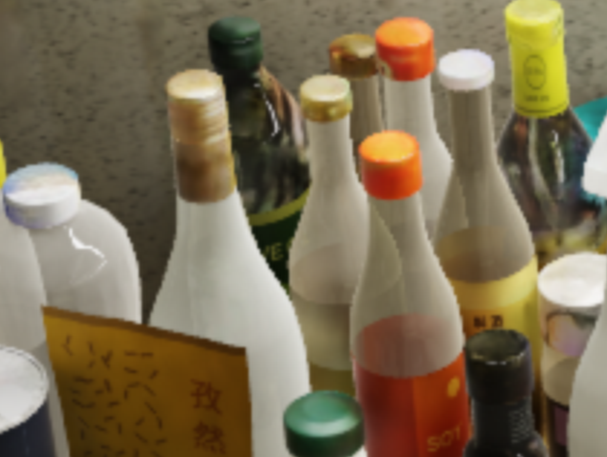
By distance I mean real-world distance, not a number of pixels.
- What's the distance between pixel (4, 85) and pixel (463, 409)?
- 1 ft
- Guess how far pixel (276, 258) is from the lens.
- 7 ft
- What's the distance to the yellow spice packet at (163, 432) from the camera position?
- 7 ft
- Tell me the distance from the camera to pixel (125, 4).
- 7 ft
